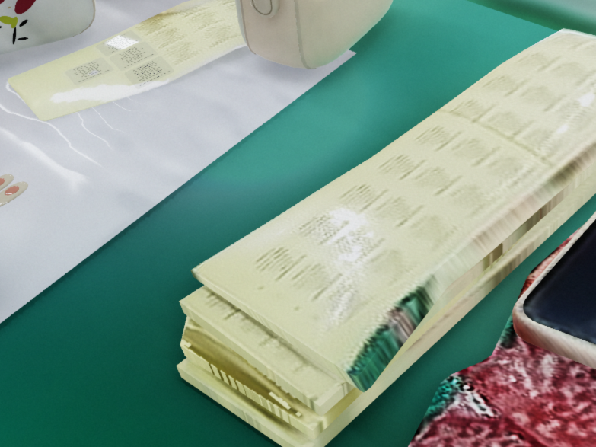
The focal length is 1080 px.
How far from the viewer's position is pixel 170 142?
62.1 centimetres

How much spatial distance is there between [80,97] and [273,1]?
5.41 inches

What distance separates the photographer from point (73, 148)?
0.627 metres

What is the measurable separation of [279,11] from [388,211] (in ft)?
0.573

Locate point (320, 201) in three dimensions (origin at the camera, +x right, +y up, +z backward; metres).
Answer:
(0.011, 0.011, -0.522)

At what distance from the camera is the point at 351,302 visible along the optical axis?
18.16 inches

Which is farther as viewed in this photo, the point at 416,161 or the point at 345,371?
the point at 416,161

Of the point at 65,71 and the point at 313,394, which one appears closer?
the point at 313,394

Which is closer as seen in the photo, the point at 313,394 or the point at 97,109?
the point at 313,394

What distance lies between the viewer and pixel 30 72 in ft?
2.273

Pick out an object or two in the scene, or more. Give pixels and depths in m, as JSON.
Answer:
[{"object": "yellow label sheet", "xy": [192, 46], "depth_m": 0.686}]

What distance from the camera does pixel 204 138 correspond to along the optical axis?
619mm

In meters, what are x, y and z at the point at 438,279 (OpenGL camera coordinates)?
(0.062, -0.025, -0.476)

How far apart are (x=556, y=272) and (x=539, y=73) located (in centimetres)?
13.7

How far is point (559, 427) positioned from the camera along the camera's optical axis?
43.5cm

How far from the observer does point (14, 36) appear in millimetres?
688

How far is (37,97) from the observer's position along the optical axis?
0.669 meters

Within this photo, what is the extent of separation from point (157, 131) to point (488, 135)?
0.200 metres
